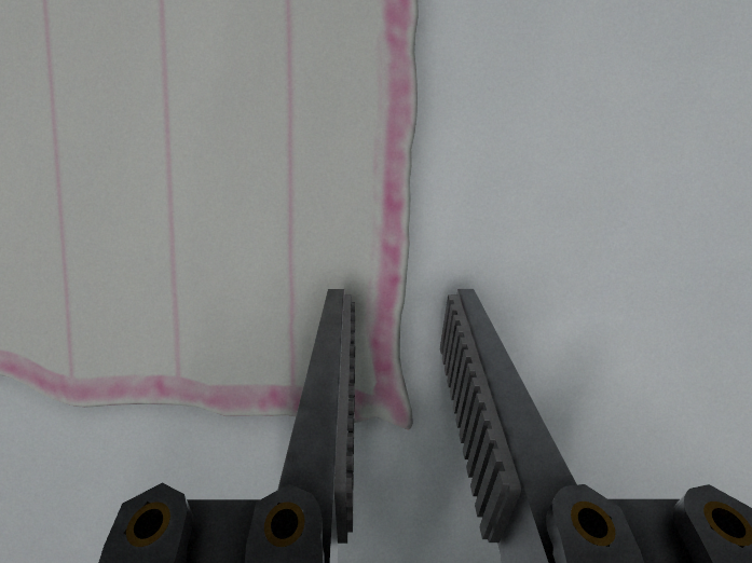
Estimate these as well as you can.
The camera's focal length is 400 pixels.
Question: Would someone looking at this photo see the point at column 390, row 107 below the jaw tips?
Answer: No.

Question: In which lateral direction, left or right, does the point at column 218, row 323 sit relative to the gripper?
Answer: Left.

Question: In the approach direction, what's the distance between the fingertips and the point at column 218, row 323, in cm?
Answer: Roughly 1.9 cm.

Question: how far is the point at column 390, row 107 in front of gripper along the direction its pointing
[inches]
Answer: Roughly 1.7 in.

